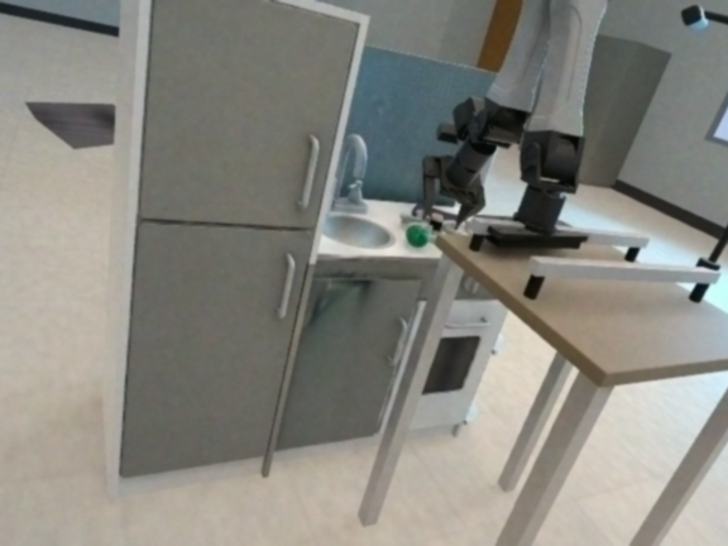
Tell me the distance from the camera to point column 186, row 322. Roughly is fine.
87 cm

Compute the norm of the vector from the cupboard door at column 345, row 343 to the freezer door at column 250, row 144. Roughly is fine.
43 cm

How far from the camera would you say the cupboard door at column 345, row 343 is? Roughly is fine.
104 cm

